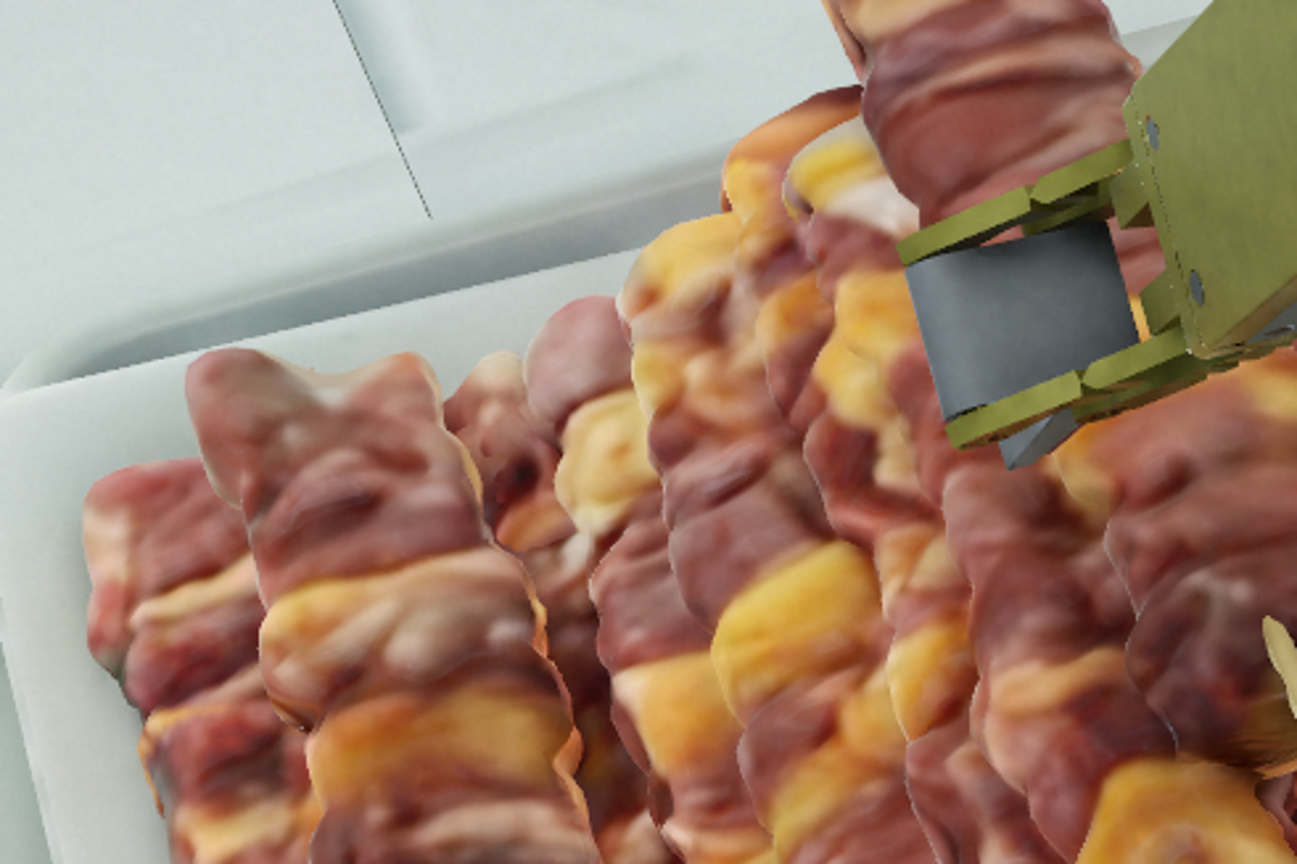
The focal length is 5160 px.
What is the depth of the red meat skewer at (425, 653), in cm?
95.6
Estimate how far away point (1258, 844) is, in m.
0.846
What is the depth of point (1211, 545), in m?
0.872
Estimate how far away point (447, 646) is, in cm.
95.7
